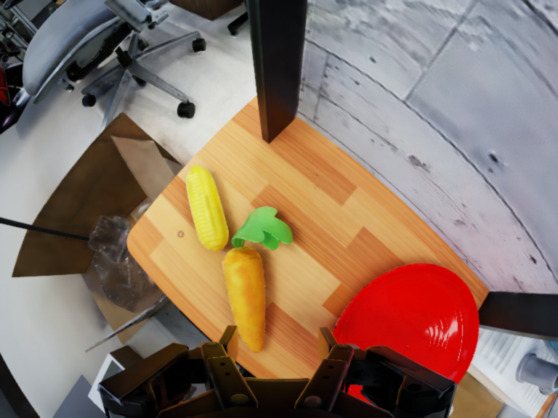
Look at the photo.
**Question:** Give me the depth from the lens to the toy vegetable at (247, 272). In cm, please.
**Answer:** Roughly 21.6 cm from the viewpoint.

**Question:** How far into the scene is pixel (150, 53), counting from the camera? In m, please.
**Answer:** Pixel (150, 53) sits about 0.851 m away.

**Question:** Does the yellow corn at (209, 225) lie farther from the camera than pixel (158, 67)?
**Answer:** Nope

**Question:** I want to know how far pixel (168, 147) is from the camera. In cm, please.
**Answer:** It's about 91.6 cm away.

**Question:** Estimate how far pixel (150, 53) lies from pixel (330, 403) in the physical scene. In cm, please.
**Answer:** roughly 121.0 cm

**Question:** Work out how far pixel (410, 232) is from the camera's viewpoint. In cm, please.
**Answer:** Maybe 25.3 cm.

